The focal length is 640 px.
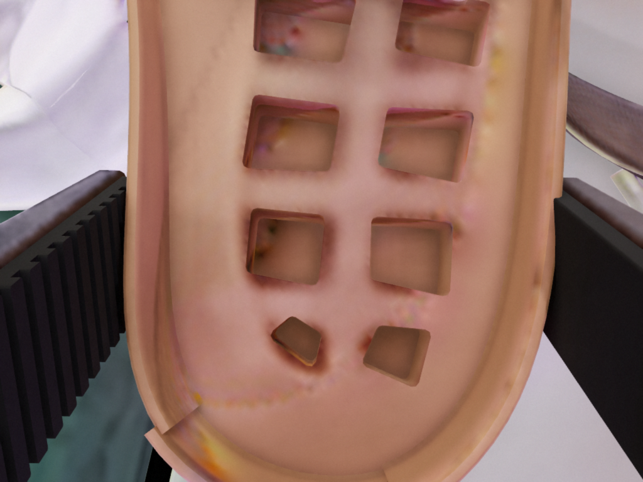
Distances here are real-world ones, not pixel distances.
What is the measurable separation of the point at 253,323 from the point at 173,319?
1.3 cm

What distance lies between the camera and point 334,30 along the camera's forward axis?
123mm

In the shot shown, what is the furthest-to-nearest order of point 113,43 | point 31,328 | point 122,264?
point 113,43
point 122,264
point 31,328

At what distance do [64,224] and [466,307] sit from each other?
0.063 metres

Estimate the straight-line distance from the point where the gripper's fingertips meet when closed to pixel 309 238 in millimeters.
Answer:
8

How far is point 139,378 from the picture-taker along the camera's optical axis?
3.43 inches

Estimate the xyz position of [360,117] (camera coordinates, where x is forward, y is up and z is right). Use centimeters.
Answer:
(10.9, 2.1, 0.7)

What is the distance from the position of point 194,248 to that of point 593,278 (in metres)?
0.061

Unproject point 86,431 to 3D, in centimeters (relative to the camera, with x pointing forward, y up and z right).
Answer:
(20.9, -6.2, -7.7)

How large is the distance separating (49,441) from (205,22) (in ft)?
0.518

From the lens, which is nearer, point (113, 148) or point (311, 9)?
point (311, 9)

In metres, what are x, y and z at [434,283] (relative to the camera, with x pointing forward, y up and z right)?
(0.118, -0.008, 0.021)

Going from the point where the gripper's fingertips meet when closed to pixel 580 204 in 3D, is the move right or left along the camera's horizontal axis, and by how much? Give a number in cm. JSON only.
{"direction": "right", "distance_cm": 3.4}

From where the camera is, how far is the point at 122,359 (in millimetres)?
211

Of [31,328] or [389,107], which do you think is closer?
[31,328]

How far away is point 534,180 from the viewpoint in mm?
100

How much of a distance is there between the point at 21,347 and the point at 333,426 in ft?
0.179

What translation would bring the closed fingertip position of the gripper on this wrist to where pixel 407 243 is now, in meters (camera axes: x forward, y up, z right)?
(0.005, -0.003, 0.013)

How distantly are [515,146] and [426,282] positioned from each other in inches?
1.13

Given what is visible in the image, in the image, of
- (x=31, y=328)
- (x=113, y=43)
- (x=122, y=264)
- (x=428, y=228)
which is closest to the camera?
(x=31, y=328)

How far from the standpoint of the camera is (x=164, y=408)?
87mm

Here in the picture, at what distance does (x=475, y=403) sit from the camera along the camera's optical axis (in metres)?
0.097

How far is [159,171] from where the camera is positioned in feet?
0.341

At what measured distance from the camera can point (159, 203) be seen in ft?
0.339

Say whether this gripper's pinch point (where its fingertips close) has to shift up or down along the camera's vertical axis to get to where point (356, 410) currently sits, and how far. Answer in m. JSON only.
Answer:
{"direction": "down", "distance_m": 0.030}

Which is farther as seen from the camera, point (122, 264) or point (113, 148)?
point (113, 148)

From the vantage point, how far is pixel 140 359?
8.8 cm
